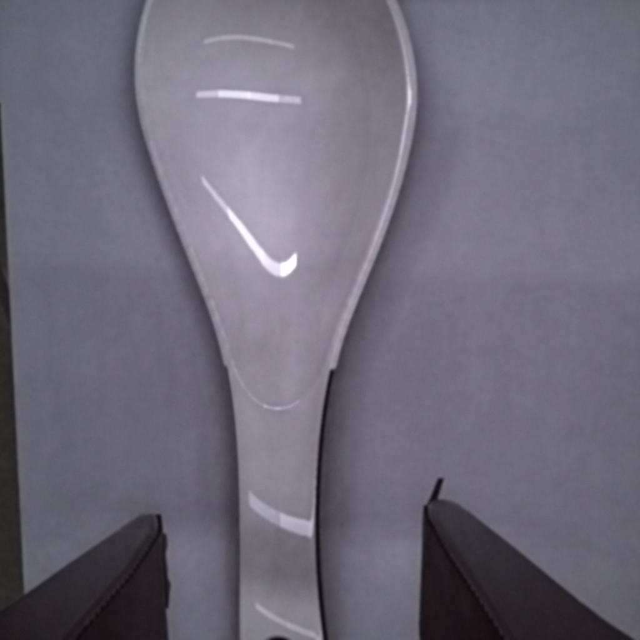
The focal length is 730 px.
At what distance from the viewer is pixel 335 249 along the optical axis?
117 mm

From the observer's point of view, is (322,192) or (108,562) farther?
(322,192)

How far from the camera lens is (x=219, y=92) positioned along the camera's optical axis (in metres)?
0.12

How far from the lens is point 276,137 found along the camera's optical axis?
12.1 centimetres

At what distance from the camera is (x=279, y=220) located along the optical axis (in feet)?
0.40

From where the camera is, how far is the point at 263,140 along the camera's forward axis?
4.78 inches

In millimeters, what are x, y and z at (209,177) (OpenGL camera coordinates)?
(-18, 23, -120)

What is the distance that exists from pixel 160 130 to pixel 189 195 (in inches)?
0.43

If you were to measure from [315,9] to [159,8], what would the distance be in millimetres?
23

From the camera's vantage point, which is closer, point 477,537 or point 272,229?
point 477,537

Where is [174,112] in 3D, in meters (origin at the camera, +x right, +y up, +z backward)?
(-0.023, 0.033, -0.116)

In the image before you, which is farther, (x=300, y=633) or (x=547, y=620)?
(x=300, y=633)

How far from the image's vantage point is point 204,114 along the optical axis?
0.12 metres

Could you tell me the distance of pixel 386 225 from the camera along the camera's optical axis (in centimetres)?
11.1

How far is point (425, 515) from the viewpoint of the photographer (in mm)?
81

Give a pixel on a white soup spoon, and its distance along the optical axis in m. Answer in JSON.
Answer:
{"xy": [270, 167], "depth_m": 0.122}

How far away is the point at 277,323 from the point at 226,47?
1.76 inches
